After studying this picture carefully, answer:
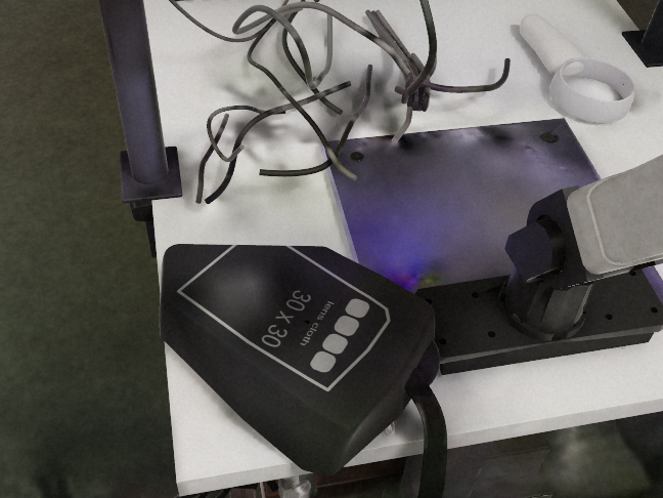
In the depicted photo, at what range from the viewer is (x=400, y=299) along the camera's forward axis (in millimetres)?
586

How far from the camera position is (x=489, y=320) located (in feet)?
2.05

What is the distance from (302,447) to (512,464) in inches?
28.45

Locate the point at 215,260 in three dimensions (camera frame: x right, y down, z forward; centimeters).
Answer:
(-8.9, 0.9, 60.7)

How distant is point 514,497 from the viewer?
3.976 feet

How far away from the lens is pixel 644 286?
2.151 ft

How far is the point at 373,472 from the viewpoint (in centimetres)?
112.3

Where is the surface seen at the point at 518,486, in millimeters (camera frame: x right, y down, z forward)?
(293, 372, 1225)

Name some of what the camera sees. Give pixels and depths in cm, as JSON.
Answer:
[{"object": "white handle", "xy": [553, 52], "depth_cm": 89.0}]

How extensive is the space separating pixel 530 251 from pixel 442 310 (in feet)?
0.34

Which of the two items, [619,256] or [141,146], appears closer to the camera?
[619,256]

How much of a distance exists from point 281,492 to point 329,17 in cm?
55.1

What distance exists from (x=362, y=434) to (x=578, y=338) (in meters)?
0.20

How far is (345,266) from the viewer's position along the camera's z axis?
0.61m

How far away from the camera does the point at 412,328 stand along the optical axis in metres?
0.57

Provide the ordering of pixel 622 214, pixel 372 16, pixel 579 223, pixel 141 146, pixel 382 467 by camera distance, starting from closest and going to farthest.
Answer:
pixel 622 214
pixel 579 223
pixel 141 146
pixel 372 16
pixel 382 467

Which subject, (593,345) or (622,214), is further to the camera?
(593,345)

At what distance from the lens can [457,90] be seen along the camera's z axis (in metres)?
0.79
